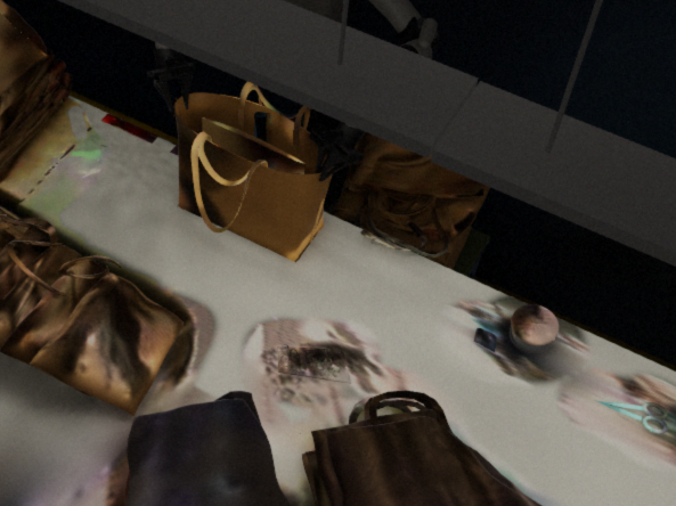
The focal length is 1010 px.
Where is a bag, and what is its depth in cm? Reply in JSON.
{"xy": [112, 345], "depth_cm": 217.6}
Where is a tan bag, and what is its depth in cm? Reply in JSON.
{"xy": [219, 176], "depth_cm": 230.0}
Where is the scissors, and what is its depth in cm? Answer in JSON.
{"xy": [665, 429], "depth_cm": 222.8}
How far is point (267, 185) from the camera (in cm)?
231.1
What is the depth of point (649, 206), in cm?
136.9
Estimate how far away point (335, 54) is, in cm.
152.6
